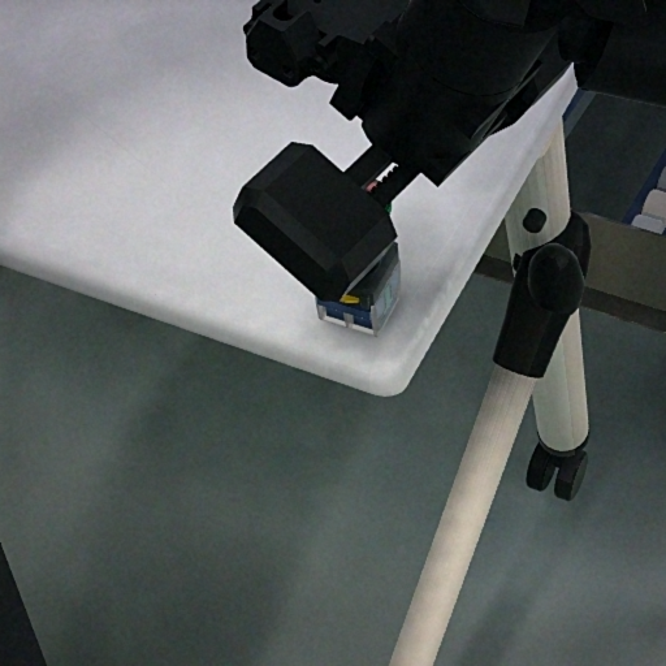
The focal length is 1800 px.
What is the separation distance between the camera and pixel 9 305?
202.6 cm

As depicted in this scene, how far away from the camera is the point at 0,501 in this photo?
1.854 meters

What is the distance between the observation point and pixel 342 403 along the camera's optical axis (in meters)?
1.906

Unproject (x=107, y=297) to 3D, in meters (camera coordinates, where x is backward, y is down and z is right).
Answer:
(-0.972, -0.019, -0.122)

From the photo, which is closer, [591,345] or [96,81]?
[96,81]

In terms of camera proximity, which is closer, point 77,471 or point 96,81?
point 96,81

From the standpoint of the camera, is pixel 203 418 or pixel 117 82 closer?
pixel 117 82

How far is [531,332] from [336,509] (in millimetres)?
506

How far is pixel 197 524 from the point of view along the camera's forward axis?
1.820 meters

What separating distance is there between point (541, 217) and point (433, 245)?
0.320 m

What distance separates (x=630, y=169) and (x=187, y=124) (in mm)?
1148

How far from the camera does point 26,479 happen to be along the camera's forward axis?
1870 millimetres

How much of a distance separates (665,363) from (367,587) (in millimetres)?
415

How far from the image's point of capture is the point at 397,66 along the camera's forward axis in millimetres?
746

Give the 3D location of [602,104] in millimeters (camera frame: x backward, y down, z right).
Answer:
(-2170, -275, 325)

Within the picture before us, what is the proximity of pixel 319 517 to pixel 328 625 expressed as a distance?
125mm

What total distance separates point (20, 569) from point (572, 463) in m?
0.560

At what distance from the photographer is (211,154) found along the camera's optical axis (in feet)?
3.341

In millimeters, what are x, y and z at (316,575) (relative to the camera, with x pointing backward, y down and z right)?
(-1773, 239, -16)

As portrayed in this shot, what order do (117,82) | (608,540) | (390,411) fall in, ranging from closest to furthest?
(117,82), (608,540), (390,411)

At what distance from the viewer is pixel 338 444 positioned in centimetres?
187.3

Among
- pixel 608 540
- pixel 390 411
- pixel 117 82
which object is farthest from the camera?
pixel 390 411

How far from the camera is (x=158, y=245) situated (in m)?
0.976
